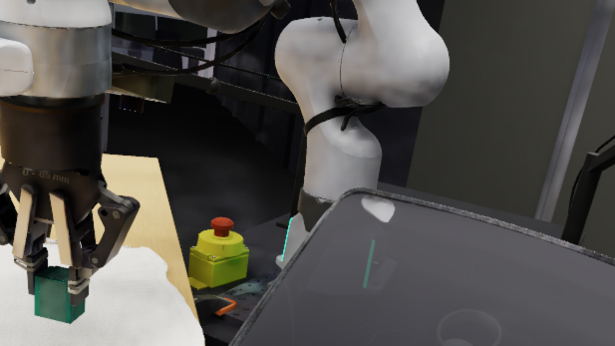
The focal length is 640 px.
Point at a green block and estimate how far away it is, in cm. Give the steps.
Pixel: (59, 307)
Endpoints: (58, 320), (61, 266)
Span in the image = sqrt((61 - 58)**2 + (320 - 266)**2) = 54 px
True span ~ 4.8 cm
Depth = focal length * true span / span in the image = 640 * 4.8 / 54 = 56.9 cm
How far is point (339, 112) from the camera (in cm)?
91.6
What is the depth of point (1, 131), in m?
0.47
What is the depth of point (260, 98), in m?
1.22
